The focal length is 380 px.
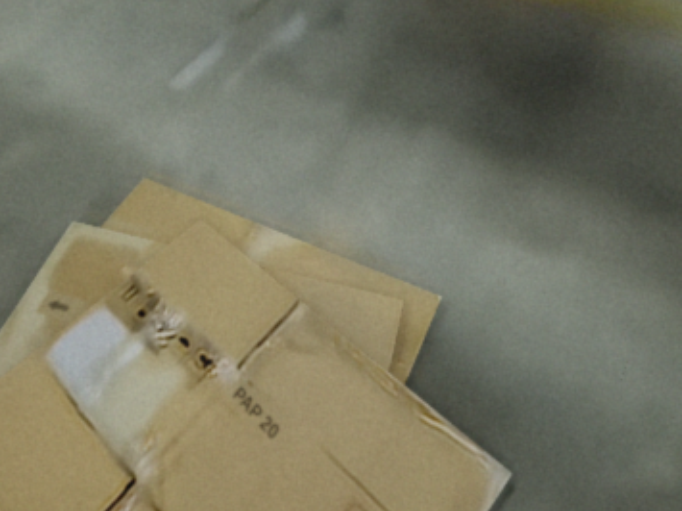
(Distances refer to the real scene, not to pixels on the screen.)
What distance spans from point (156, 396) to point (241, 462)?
0.131 meters

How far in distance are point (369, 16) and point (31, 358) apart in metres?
0.890

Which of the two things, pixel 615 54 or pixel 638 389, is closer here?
pixel 638 389

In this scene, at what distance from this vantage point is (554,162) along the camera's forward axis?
635 millimetres

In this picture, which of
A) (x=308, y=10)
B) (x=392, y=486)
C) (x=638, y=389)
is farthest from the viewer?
(x=308, y=10)

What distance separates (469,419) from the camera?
448 mm

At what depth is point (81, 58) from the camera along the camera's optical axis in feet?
2.688

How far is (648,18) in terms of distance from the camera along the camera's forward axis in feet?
2.659

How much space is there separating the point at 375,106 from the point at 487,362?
1.590ft

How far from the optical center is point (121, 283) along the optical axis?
51.9 cm

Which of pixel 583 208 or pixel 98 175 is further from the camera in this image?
pixel 98 175

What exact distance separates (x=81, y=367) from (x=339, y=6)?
0.877 meters

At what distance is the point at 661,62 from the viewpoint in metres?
0.744

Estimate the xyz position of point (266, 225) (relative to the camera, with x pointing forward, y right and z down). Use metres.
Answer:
(0.590, -0.120, -0.045)

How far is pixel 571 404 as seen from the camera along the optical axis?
0.454 m

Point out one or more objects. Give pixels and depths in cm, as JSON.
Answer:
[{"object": "flattened cardboard sheet", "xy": [73, 264], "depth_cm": 54.9}]

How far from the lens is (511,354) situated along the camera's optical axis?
1.589 ft

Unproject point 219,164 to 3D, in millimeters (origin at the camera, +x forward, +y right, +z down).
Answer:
(656, -214, -157)
